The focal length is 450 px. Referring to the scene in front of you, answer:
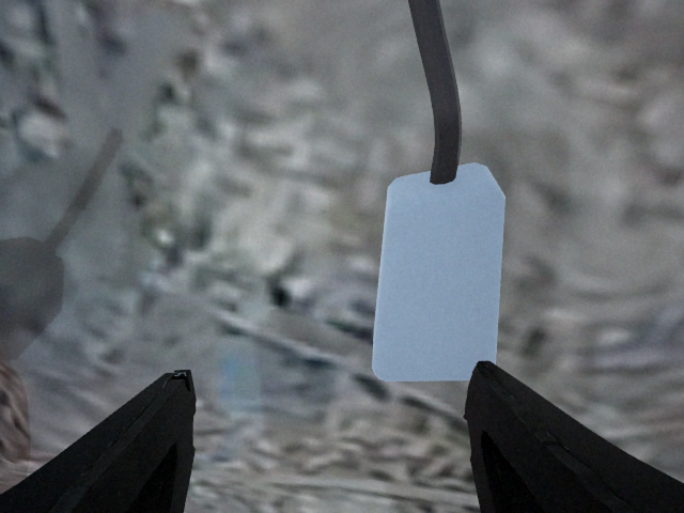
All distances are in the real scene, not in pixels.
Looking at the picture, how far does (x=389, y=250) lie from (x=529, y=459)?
0.06 meters

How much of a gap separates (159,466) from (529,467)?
6.4cm

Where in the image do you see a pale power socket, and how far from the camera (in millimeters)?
(460, 329), 124 millimeters

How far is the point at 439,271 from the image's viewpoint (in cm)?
11.6

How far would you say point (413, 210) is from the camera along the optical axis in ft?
0.36

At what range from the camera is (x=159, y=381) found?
0.09 metres

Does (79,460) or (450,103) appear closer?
(79,460)

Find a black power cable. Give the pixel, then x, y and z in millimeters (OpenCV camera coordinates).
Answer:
(439,89), at (23, -39, 104)

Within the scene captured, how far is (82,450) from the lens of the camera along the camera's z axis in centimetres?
6.3

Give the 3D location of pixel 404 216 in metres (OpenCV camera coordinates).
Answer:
(0.015, -0.010, 0.110)

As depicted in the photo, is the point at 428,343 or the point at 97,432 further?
the point at 428,343

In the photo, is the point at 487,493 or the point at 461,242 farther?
the point at 461,242

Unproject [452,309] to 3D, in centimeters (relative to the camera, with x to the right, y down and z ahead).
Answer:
(3.0, 1.4, 12.1)

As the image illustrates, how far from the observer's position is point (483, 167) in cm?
12.1

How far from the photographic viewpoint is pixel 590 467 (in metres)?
0.06

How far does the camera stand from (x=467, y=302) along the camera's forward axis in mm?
120

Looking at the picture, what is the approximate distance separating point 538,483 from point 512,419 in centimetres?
1.0

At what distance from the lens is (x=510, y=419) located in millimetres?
72

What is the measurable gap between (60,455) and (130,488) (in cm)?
1.1
